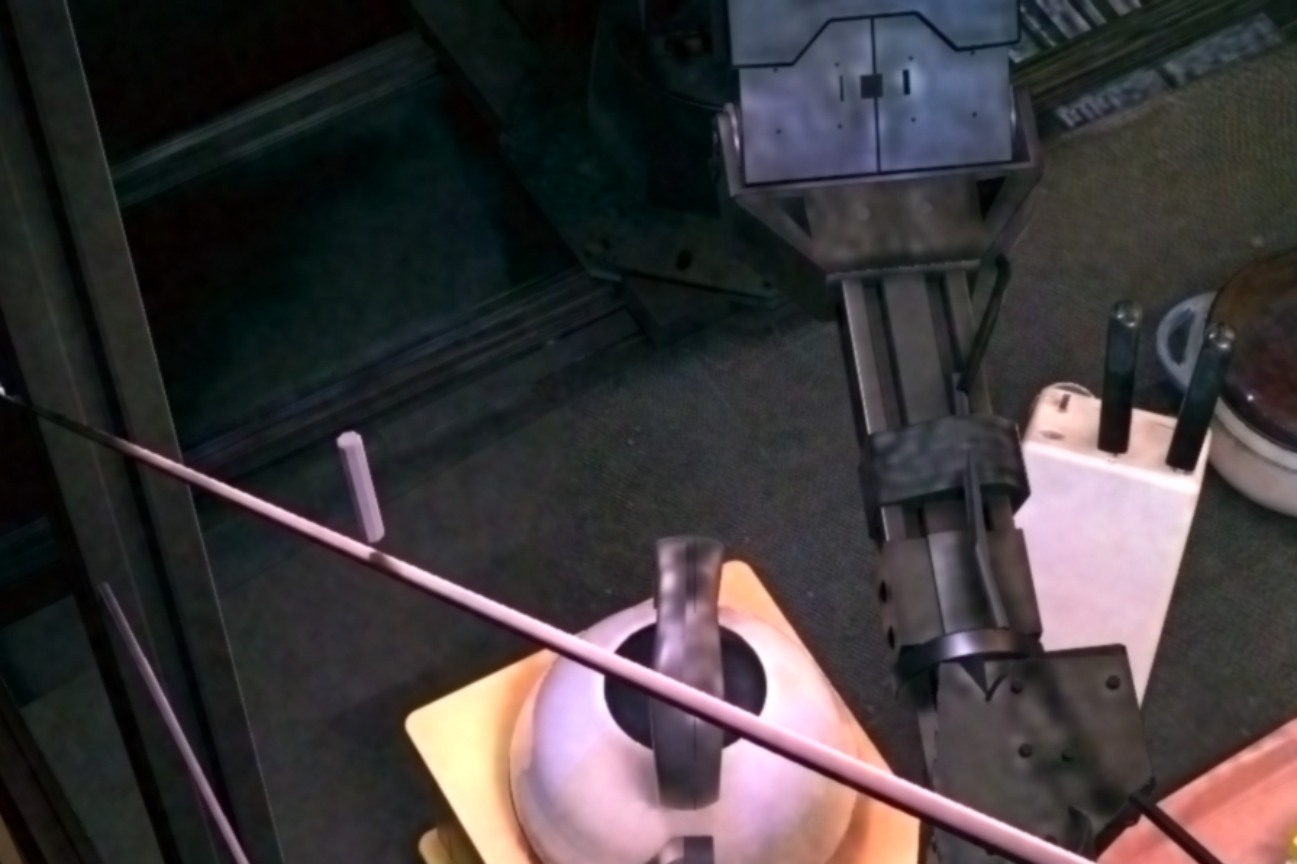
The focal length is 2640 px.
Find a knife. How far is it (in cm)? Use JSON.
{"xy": [1194, 413], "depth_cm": 100.6}
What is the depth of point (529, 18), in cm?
127.5
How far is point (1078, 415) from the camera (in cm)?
105.5
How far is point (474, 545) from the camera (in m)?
1.168
